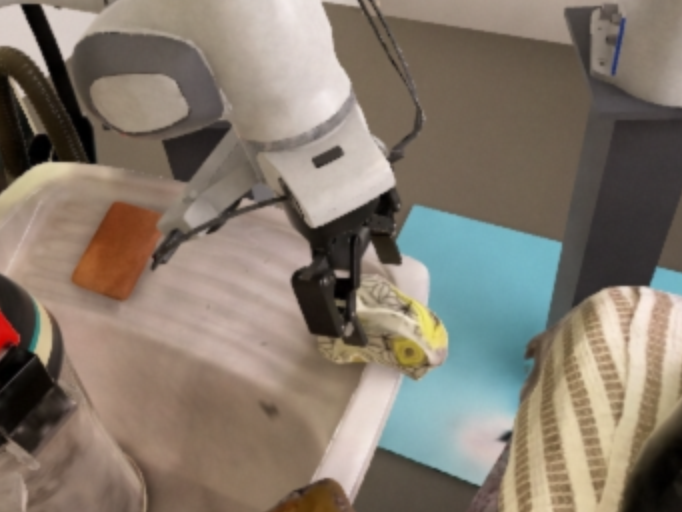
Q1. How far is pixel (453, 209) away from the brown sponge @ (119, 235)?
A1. 1126 mm

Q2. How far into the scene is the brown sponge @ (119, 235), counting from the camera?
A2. 790 mm

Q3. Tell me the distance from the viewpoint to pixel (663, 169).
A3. 980 mm

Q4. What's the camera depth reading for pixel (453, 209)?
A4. 1784 mm

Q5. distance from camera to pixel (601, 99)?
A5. 851 mm

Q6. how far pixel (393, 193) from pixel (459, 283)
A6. 1032 mm

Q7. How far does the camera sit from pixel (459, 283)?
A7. 1630 mm

